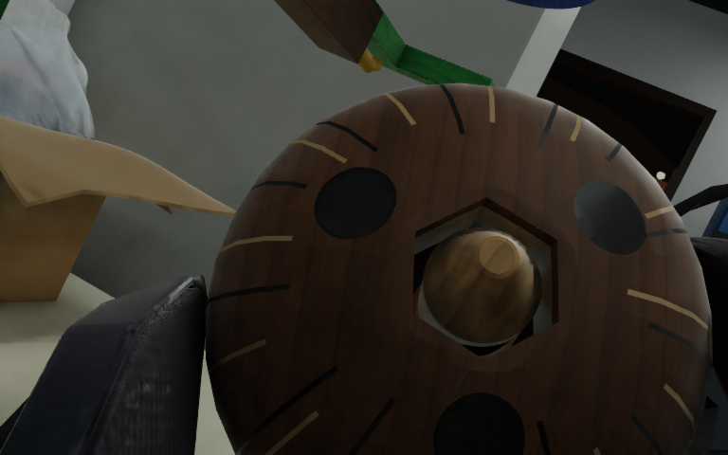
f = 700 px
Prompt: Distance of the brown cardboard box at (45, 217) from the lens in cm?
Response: Roughly 58.1 centimetres.

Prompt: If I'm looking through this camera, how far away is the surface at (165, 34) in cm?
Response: Roughly 83.2 centimetres.

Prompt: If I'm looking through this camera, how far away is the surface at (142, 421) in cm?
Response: Roughly 6.9 centimetres.

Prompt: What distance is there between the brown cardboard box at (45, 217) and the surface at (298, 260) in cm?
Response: Roughly 56.7 centimetres.

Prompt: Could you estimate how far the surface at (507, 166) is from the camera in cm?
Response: Roughly 7.5 centimetres.

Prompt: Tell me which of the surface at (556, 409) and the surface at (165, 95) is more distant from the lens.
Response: The surface at (165, 95).

